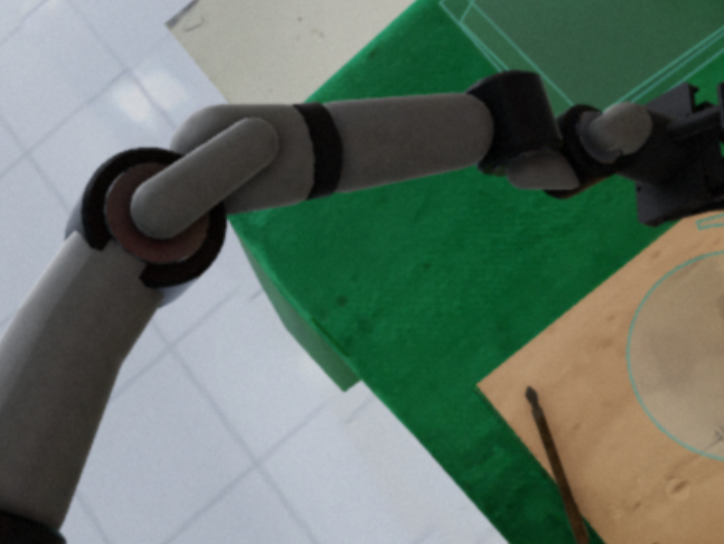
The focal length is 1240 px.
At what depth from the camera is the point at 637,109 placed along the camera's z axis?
92.4cm

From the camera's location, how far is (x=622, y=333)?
3.465ft

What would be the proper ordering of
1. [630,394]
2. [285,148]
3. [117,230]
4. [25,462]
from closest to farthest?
[25,462] < [117,230] < [285,148] < [630,394]

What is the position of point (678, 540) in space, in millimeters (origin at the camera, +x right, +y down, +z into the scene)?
(248, 210, 983)

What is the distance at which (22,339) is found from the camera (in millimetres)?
684

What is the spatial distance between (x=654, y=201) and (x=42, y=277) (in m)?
0.492

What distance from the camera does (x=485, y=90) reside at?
2.828 feet

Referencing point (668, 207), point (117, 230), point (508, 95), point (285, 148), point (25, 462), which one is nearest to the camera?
point (25, 462)

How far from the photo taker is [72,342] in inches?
26.95

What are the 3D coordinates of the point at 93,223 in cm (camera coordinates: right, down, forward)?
(-15.5, -2.8, 71.2)

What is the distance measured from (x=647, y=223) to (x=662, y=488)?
8.42 inches

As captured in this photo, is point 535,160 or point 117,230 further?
point 535,160

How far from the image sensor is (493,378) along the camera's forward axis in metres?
1.075

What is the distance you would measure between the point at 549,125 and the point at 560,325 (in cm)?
26.3

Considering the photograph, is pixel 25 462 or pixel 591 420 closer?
pixel 25 462

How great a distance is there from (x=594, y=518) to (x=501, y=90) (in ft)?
1.208

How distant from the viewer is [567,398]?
104.9 centimetres

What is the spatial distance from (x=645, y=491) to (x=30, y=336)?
0.539 m

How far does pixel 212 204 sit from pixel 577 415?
0.442 meters

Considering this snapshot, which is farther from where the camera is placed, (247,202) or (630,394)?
(630,394)

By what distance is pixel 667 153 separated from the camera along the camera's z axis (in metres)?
0.941

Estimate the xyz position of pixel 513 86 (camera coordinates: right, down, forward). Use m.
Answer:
(0.106, -0.129, 0.859)

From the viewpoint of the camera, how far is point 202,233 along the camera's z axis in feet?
2.403
